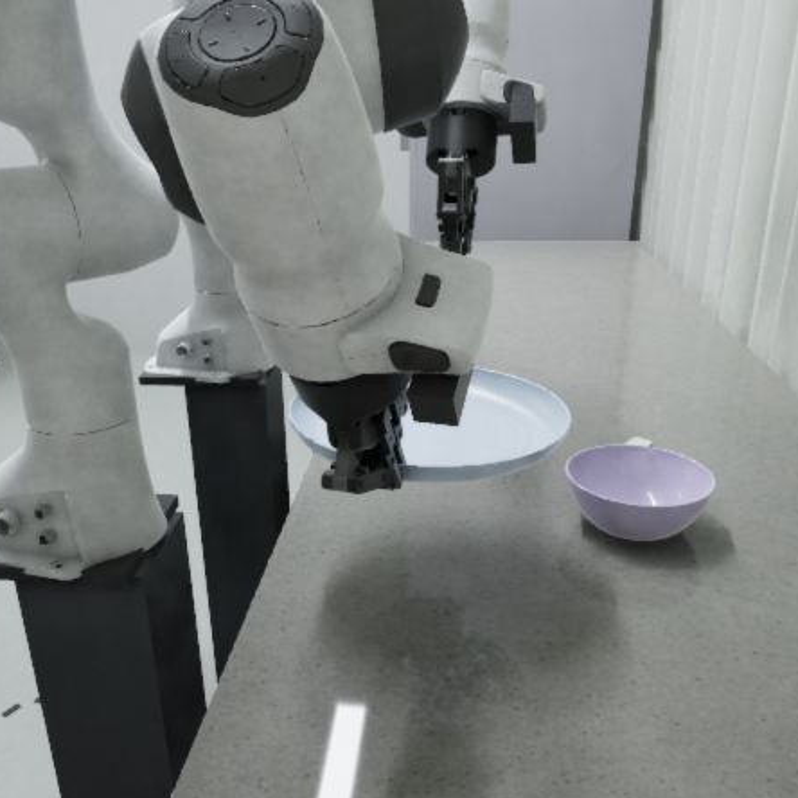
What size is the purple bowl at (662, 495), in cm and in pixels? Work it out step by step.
Actual size ≈ 12.8 cm
Edge pixels: (571, 492), (711, 492)
Size in pixels = 711 − 571 = 140 px
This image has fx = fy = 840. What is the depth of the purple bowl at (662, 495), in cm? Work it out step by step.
Distance from the camera = focal length × actual size / size in pixels = 840 × 12.8 / 140 = 76.8 cm
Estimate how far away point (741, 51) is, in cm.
144.9
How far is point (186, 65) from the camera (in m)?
0.330
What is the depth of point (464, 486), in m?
0.909
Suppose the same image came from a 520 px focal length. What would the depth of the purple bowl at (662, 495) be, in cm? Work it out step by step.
Distance from the camera = focal length × actual size / size in pixels = 520 × 12.8 / 140 = 47.5 cm
